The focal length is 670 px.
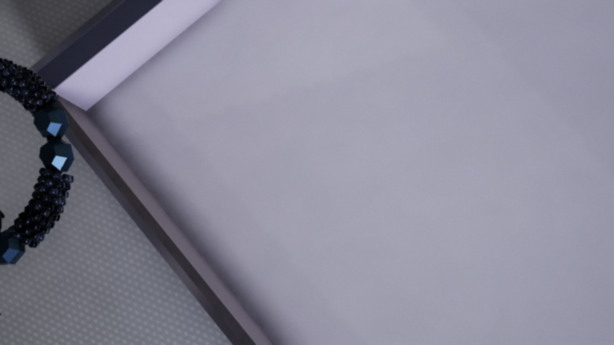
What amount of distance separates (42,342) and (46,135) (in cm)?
9.2

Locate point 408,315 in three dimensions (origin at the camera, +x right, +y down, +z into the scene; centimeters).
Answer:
(3.1, 4.4, 20.6)

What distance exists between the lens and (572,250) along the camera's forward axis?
0.677 feet

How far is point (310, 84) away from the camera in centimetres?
21.7

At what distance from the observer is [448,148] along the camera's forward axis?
0.695ft

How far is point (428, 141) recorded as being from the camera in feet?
0.697

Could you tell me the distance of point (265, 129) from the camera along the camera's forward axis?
0.707 ft

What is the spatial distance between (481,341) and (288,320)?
5.9 cm

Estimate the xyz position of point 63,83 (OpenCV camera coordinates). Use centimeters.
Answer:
(-7.0, -2.6, 19.4)

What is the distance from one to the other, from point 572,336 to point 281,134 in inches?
4.25

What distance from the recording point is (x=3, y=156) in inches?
8.72

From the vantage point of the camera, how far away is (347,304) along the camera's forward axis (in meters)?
0.207

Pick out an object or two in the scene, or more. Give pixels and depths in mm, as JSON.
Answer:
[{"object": "dark blue bead bracelet", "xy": [9, 245], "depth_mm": 146}]

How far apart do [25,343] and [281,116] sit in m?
0.108

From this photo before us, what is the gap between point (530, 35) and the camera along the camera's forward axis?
21.5cm
